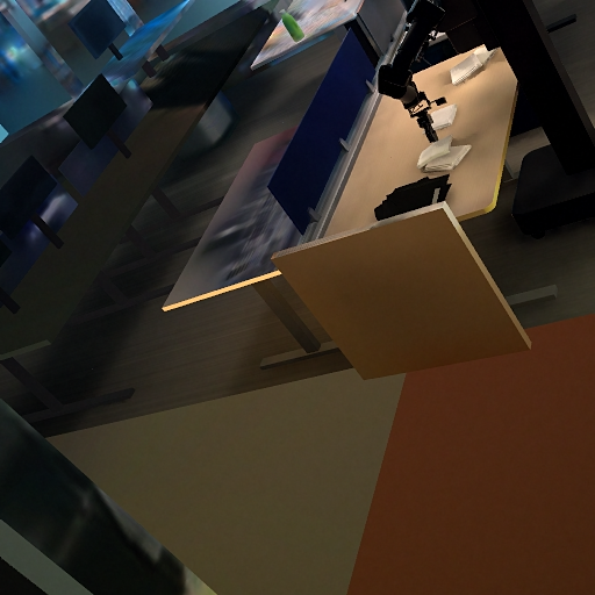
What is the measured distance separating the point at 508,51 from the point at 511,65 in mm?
71

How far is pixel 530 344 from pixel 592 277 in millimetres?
444

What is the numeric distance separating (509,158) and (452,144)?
124.7 centimetres

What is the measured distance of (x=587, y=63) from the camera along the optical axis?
214.26 inches

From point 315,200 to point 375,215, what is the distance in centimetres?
36.9

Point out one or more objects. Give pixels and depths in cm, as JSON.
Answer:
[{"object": "folded white towel", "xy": [434, 153], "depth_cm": 395.7}]

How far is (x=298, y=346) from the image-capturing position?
495.7cm

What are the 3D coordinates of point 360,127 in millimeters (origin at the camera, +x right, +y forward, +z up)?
(339, 4643, 912)

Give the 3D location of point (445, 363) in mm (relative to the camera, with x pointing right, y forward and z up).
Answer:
(698, 4083, -309)

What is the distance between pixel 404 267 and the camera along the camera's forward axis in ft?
12.255

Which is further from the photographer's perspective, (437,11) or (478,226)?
(478,226)

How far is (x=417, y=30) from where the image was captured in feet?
12.094

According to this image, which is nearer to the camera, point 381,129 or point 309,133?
point 309,133

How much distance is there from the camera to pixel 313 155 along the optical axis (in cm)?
422.3

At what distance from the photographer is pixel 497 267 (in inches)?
173.98

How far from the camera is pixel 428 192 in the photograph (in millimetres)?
3713

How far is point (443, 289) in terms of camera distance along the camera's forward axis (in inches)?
147.82

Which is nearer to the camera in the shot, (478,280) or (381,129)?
(478,280)
